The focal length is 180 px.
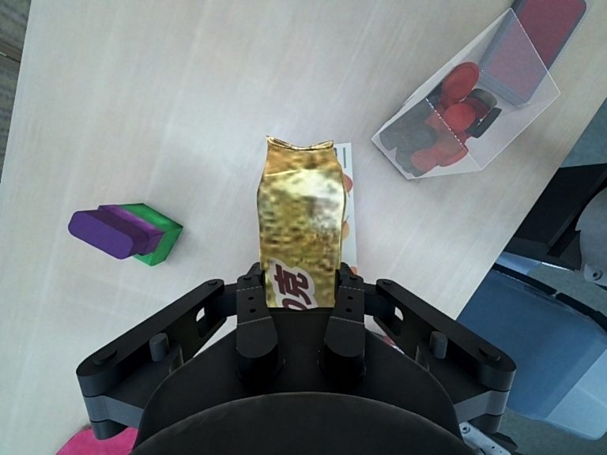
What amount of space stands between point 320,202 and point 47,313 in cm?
45.7

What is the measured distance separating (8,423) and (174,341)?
0.59 m

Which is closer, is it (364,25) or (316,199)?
(316,199)

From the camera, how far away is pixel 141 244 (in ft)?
0.63

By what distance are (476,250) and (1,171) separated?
1.34 m

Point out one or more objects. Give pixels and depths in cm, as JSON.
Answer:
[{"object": "gold snack packet", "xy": [295, 233], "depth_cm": 11.9}, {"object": "clear box", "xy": [474, 107], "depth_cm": 14.1}, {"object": "purple toy block", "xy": [124, 235], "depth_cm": 18.0}]

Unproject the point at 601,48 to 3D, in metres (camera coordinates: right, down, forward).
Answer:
(0.389, -0.234, 0.235)

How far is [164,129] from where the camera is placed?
0.767 feet

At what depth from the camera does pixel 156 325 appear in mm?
70

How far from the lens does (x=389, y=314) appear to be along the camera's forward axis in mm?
101

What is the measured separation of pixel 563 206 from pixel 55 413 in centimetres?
91.8

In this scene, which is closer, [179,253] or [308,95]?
[308,95]

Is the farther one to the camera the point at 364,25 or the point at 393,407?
the point at 364,25

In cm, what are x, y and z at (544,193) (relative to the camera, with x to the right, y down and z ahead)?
(42.9, -6.1, 32.0)

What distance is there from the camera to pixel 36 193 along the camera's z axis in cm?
24.2

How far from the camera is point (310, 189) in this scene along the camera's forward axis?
0.11m

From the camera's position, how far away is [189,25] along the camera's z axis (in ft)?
0.70

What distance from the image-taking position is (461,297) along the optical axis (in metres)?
0.30
